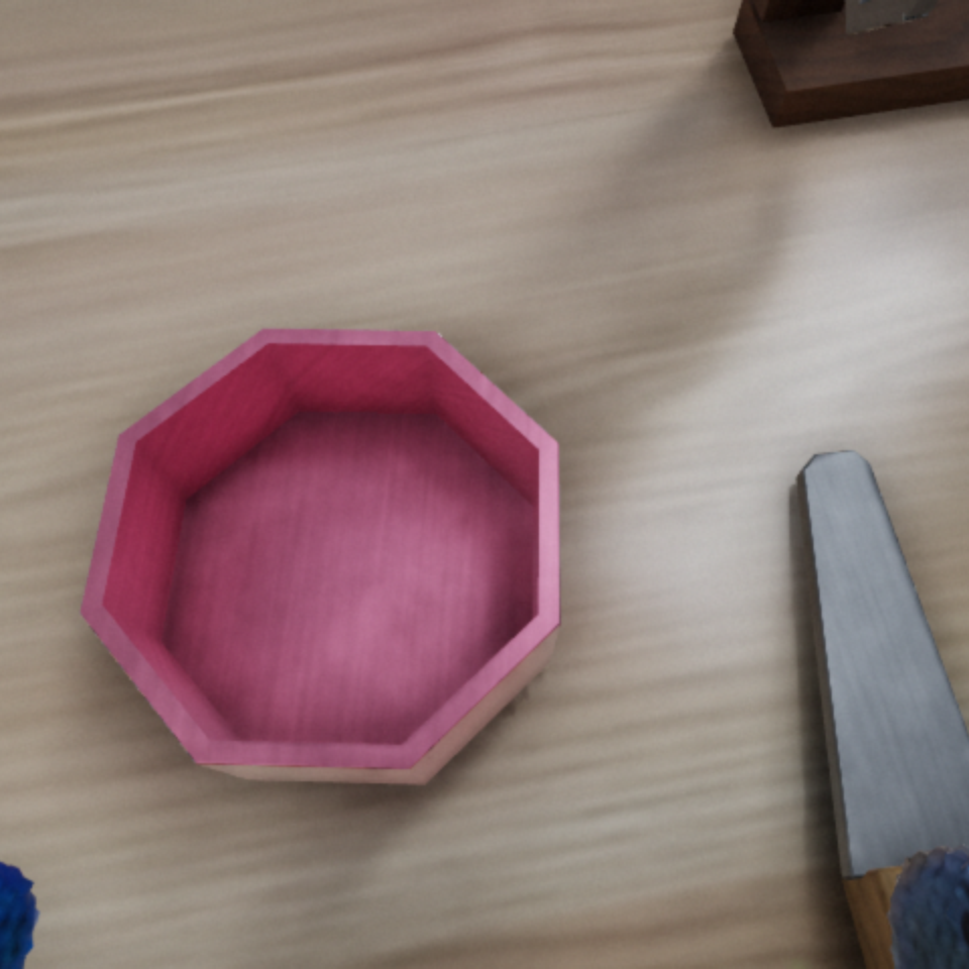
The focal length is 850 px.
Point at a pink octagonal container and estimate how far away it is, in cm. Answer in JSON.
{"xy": [416, 564], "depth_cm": 14.3}
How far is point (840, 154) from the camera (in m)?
0.182
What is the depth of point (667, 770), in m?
0.133
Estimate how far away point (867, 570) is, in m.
0.139
